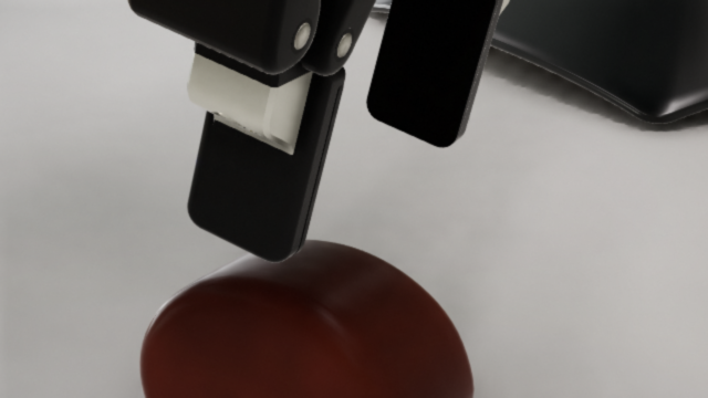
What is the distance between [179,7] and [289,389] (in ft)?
0.319

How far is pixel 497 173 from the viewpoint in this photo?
48.9cm

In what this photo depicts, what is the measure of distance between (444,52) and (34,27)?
379mm

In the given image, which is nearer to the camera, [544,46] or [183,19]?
[183,19]

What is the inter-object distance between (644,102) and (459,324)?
172 mm

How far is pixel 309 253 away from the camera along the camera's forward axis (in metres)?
0.321

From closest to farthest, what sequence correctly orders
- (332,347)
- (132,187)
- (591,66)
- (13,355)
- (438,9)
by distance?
(332,347) < (438,9) < (13,355) < (132,187) < (591,66)

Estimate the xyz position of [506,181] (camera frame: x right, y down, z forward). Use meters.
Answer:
(0.046, -0.005, 0.481)

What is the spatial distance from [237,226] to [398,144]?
24.2 centimetres

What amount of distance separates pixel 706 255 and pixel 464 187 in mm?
83

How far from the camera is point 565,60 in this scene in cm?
55.8

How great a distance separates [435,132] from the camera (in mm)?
336

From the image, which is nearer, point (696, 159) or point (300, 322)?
point (300, 322)

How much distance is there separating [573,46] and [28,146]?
19.3 cm

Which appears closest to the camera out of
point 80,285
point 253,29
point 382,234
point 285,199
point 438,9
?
point 253,29

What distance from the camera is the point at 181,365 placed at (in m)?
0.317

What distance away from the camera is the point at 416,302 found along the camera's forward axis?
1.038 feet

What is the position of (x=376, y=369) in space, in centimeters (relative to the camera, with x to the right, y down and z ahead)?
(0.4, 3.2, 29.9)

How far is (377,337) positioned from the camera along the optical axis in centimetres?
30.3

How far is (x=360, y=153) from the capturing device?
509 mm

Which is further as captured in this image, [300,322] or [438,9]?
[438,9]

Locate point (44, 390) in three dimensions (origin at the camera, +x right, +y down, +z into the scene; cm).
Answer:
(-6.9, 4.3, 35.4)

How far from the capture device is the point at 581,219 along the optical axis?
0.450 metres
